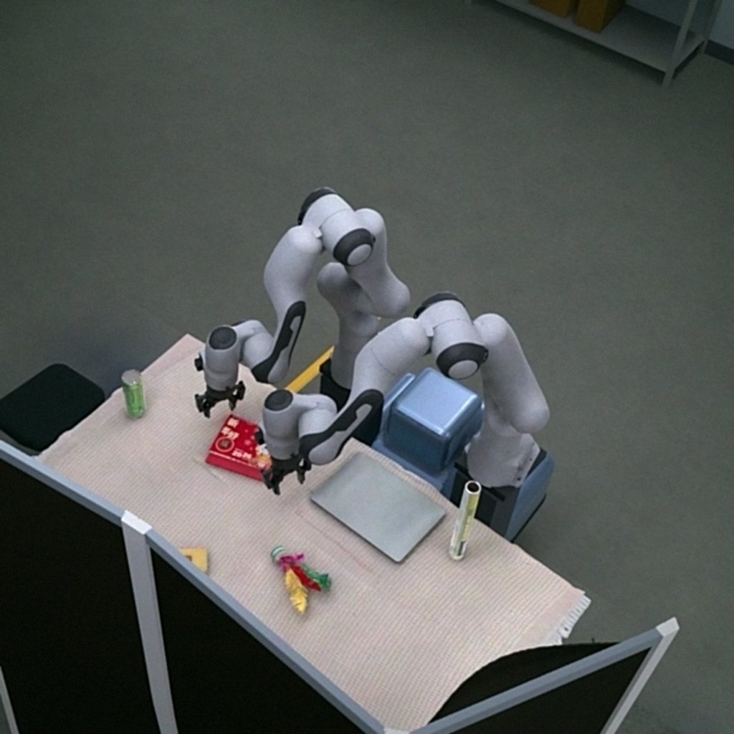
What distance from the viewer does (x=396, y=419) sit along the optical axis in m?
3.103

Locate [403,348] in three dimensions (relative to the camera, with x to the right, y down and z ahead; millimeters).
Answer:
(82, -41, 2415)

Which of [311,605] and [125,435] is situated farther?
[125,435]

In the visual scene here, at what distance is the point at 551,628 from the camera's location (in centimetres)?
268.4

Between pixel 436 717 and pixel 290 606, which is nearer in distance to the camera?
pixel 436 717

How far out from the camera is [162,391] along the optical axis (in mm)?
3085

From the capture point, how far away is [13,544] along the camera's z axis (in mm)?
1959

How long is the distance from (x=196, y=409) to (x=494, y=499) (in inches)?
34.17

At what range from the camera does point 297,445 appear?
8.679 ft

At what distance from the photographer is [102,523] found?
1.668 m

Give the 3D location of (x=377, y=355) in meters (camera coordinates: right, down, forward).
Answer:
(0.023, -0.027, 2.443)

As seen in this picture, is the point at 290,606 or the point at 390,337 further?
the point at 290,606

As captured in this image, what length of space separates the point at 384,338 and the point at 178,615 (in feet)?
2.964

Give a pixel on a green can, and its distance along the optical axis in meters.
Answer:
(136,393), 2.934 meters

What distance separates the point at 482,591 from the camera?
273.9cm

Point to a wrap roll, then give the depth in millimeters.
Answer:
[460, 536], 2706 millimeters

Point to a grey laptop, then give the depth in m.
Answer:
(383, 512), 2.853 m

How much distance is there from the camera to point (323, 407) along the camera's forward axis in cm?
258.3

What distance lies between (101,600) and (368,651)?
0.904m

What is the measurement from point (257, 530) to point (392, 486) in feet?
1.249

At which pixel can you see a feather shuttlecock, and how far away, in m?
[280, 556], 2.716 m
